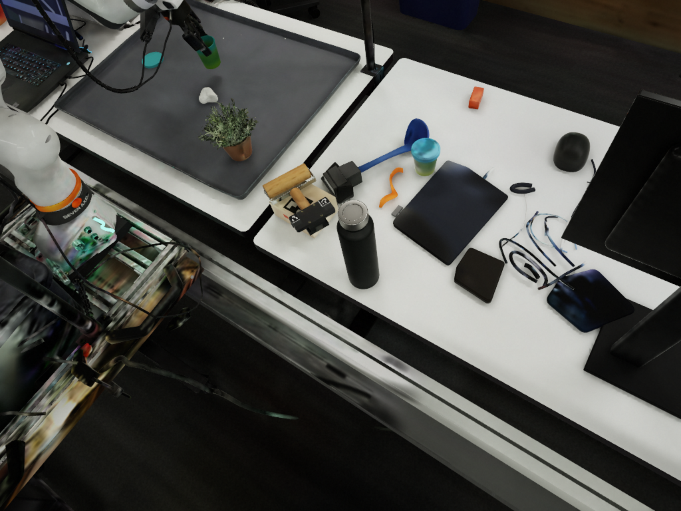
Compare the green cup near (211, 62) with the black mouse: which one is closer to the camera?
black mouse
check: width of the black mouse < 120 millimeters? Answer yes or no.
yes
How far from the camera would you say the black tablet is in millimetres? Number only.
1160
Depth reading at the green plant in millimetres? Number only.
1218
